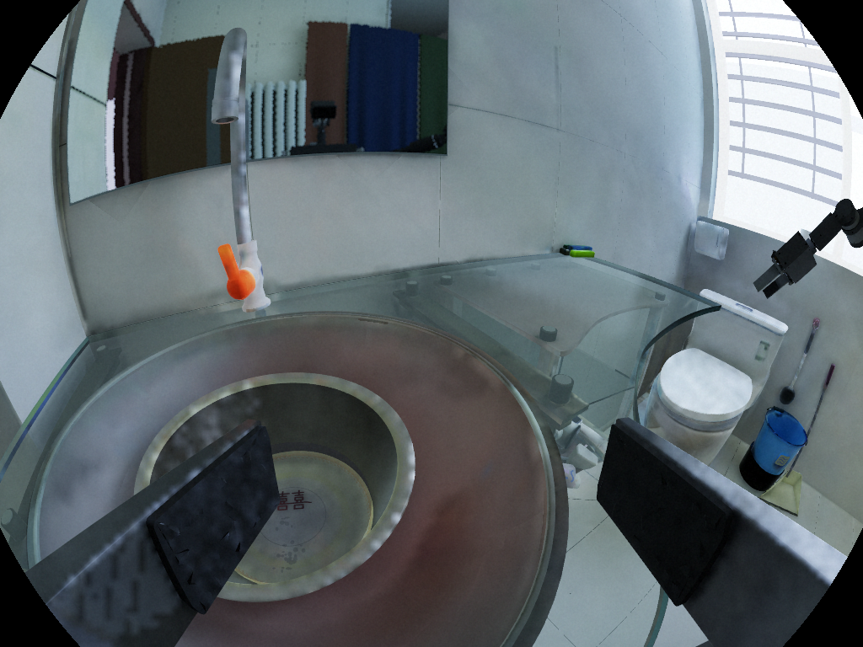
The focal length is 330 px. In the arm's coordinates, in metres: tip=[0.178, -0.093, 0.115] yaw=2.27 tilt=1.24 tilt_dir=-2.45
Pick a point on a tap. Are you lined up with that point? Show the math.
Tap: at (233, 56)
Going straight down, the gripper lands at: (432, 617)
Error right in the image ≈ -0.147 m
Error up in the image ≈ 0.167 m
Image right, in the arm's axes = (cos(yaw), sin(yaw)) = (cos(2.27), sin(2.27)) = (-0.644, 0.765)
Image up, in the arm's axes = (-sin(yaw), cos(yaw)) = (-0.765, -0.644)
Move = error right · image right + error up · image up = -0.147 · (-0.644, 0.765) + 0.167 · (-0.765, -0.644) = (-0.033, -0.220) m
Goal = tip + move = (0.178, -0.093) + (-0.033, -0.220) = (0.145, -0.313) m
Length of the move = √((-0.033)² + (-0.220)²) = 0.222 m
Lined up (within 0.02 m)? 0.222 ≥ 0.02, so no
